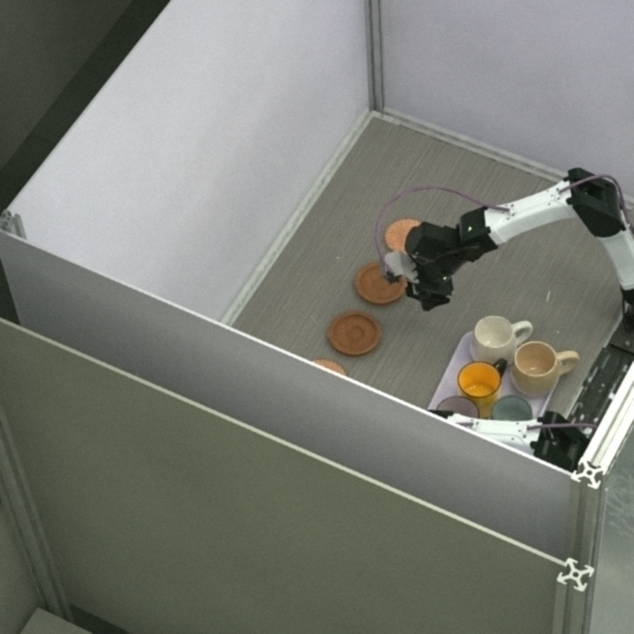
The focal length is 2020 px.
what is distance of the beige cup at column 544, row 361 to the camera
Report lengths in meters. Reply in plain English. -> 4.10 meters or so.
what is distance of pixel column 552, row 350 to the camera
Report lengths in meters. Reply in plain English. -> 4.04 meters or so.
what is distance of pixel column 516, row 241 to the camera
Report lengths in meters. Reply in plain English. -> 4.32 meters or so.
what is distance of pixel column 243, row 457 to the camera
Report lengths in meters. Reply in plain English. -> 3.07 meters or so.
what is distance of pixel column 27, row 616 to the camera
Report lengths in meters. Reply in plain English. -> 3.91 meters or so.
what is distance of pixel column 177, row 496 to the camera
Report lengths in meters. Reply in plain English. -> 3.30 meters or so.
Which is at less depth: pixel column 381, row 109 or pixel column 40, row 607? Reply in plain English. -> Pixel column 40, row 607 sits closer.
